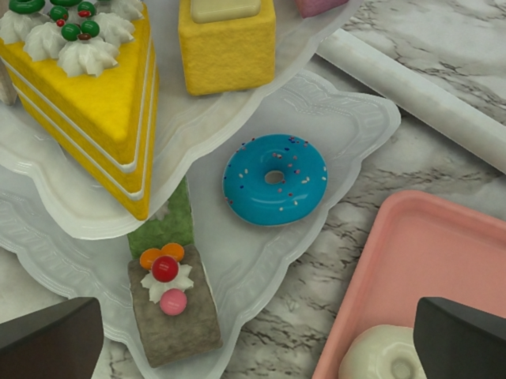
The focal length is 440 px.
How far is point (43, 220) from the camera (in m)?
0.275
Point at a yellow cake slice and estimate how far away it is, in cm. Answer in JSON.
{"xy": [61, 54], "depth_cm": 11.9}
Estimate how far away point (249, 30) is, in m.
0.141
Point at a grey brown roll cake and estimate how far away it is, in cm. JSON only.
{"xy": [184, 323], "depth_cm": 20.1}
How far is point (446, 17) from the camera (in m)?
0.389
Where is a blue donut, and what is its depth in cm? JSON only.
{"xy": [276, 199], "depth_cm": 25.9}
